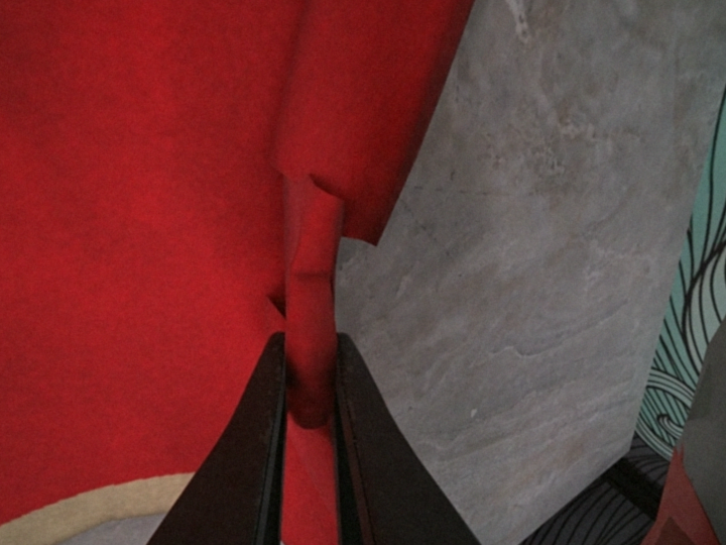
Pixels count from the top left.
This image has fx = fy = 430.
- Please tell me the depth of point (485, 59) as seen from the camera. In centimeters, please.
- Roughly 20.8 cm from the viewpoint.
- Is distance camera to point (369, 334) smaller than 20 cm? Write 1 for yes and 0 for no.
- 0
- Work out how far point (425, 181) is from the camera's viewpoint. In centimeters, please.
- Close to 22.1 cm.
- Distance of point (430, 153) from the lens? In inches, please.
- Roughly 8.5 in.
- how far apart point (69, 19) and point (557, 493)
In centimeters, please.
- It comes to 62.7 cm.
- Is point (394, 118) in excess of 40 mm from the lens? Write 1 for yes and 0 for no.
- 1
